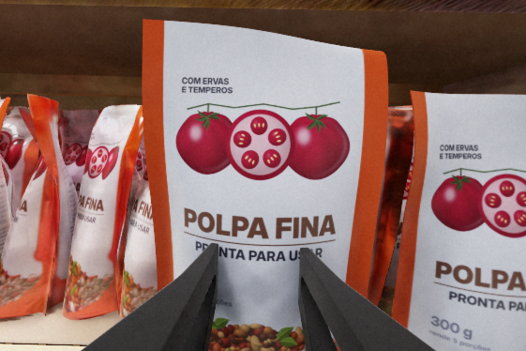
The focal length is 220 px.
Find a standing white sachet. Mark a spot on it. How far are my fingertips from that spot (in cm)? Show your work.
Where the fingertips would meet: pixel (258, 251), depth: about 10.4 cm
Standing white sachet: pixel (106, 235), depth: about 17.5 cm
Forward = object depth - fingertip depth = 17.5 - 10.4 = 7.1 cm
Right of the fingertips: about -12.1 cm
Down from the fingertips: about 1.9 cm
Straight-line distance = sqrt(forward^2 + right^2 + down^2) = sqrt(7.1^2 + (-12.1)^2 + 1.9^2) = 14.2 cm
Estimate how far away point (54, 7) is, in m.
0.338
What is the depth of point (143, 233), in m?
0.165
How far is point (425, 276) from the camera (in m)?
0.114
